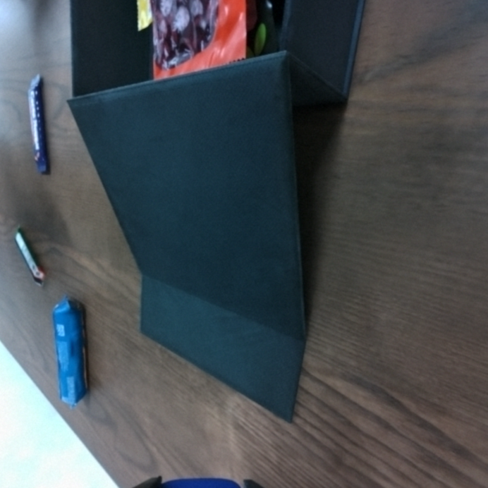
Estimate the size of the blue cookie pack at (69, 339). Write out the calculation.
Real span ≈ 17.2 cm
Edges: (66, 294), (75, 404)
Span in the image = √((75 - 66)² + (404 - 294)²) = 110 px
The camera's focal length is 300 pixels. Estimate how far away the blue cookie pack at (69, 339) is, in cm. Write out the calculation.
Distance from the camera = focal length · real span / span in the image = 300 · 17.2 / 110 = 46.9 cm
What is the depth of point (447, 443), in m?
0.176
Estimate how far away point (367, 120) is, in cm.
18.1
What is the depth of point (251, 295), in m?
0.234
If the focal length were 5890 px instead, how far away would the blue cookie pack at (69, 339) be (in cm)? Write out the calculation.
Distance from the camera = focal length · real span / span in the image = 5890 · 17.2 / 110 = 921.0 cm
